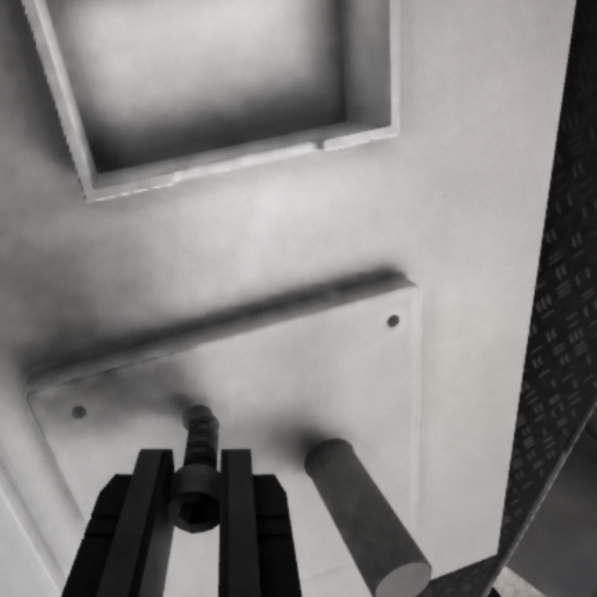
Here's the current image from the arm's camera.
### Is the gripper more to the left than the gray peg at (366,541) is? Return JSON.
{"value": true}

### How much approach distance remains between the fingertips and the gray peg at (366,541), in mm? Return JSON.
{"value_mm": 6}

